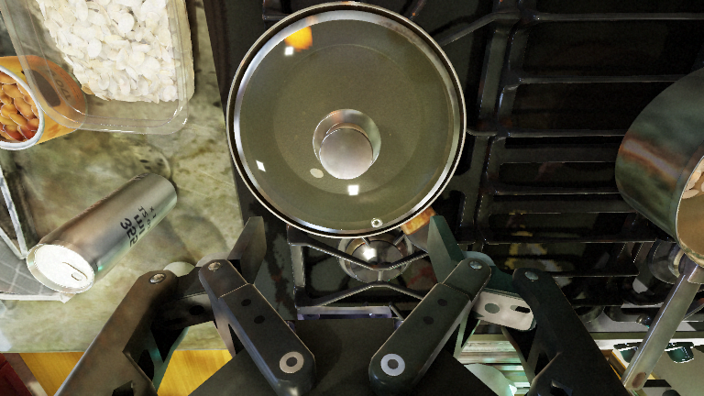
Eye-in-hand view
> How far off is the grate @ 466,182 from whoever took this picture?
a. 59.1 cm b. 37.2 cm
b
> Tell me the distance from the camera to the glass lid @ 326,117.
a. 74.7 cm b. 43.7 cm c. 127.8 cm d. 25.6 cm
d
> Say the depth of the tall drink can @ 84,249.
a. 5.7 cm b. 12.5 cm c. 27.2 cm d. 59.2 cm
c
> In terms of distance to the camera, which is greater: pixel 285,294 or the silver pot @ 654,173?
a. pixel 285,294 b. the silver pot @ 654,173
a
